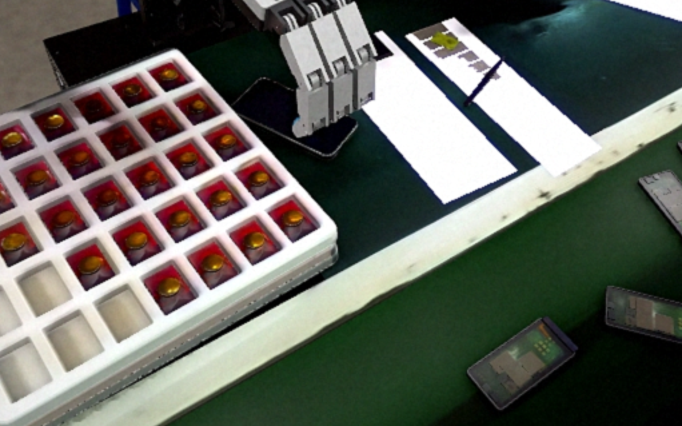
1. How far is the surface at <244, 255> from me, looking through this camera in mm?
~750 mm
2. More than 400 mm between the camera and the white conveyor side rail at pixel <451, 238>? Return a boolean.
True
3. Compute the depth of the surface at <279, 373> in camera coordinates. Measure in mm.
~721 mm
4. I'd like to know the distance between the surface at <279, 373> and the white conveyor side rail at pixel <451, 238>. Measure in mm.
~252 mm
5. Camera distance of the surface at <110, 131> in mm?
~847 mm
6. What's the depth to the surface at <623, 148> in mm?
~925 mm
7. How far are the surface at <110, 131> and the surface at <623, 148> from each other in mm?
~647 mm
